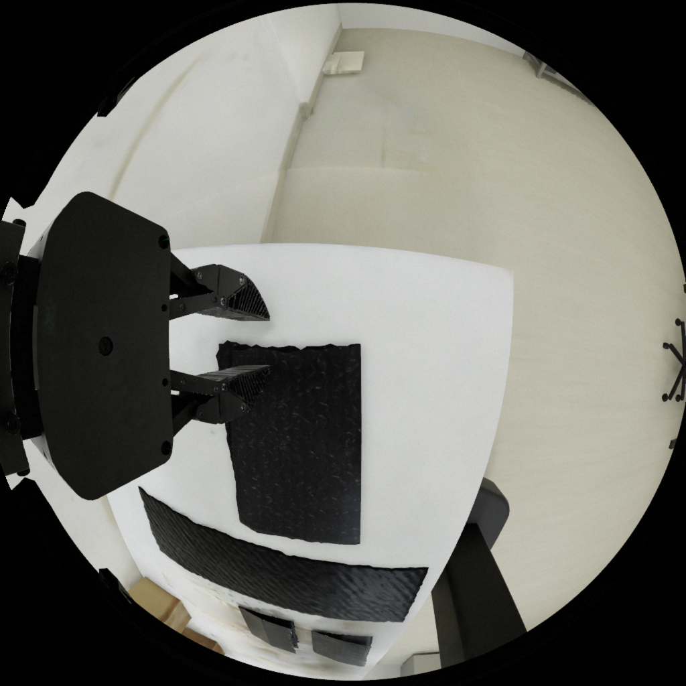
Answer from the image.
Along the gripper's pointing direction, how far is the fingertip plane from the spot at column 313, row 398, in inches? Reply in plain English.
The forward distance from the fingertips along the gripper's pointing direction to the spot at column 313, row 398 is 0.8 inches.
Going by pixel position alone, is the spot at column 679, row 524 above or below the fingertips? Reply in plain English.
The spot at column 679, row 524 appears below the fingertips in the picture.
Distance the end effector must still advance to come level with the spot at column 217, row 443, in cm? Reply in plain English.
The fingertips would come level with the spot at column 217, row 443 after a forward move of 2.9 centimeters.
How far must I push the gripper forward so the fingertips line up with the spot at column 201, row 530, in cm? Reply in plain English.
Along the tool axis, the spot at column 201, row 530 sits beyond the tool tip by 2.4 centimeters.
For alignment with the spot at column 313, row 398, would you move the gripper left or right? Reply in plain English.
In this image, the spot at column 313, row 398 sits on the gripper's right.
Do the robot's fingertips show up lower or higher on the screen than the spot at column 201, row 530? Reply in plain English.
In the shot, the robot's fingertips appear higher than the spot at column 201, row 530.
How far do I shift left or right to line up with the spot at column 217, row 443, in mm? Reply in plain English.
In the left-right direction, the spot at column 217, row 443 is displaced from the claw by 70 millimeters to the left.
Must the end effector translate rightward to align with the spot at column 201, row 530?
No
